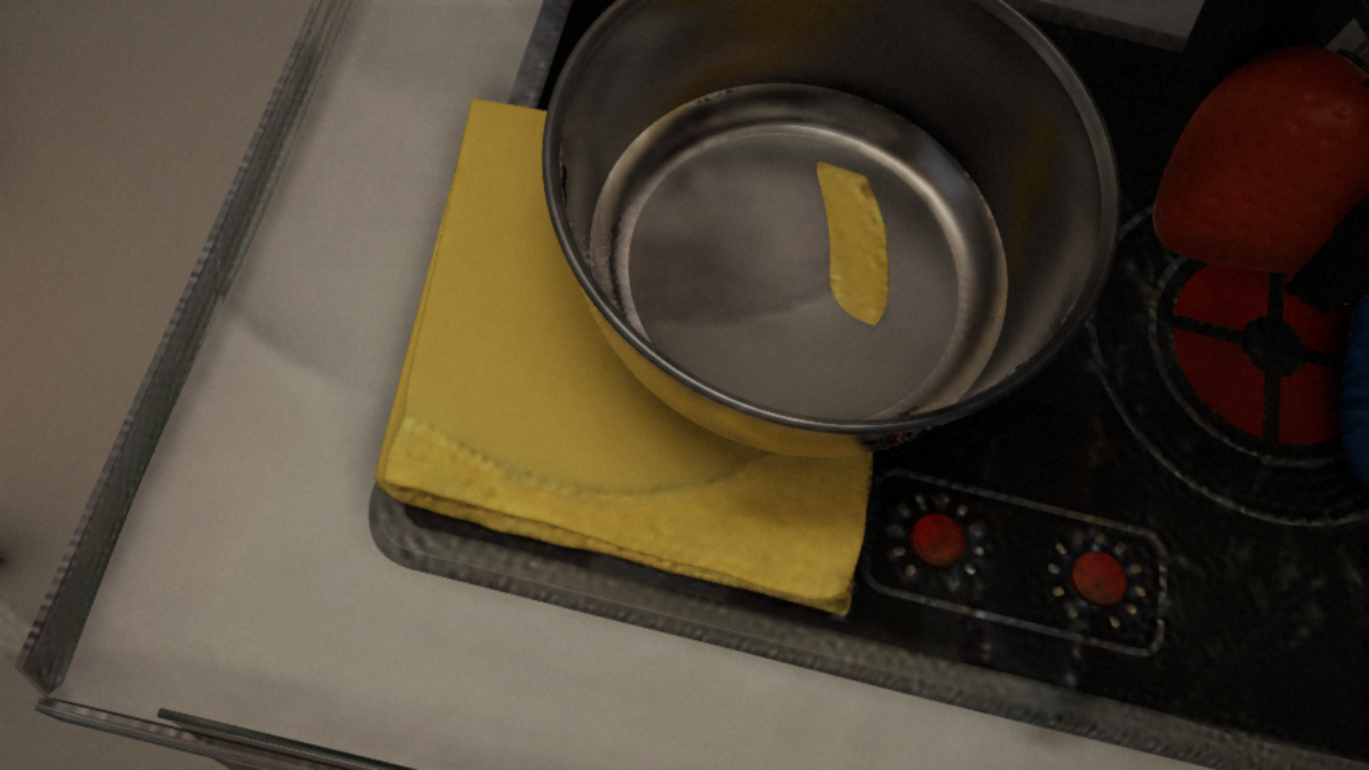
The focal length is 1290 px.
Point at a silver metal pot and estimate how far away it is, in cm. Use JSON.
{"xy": [745, 316], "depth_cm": 29.4}
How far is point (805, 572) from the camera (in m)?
0.269
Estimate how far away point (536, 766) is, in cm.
25.9
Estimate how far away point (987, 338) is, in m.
0.293
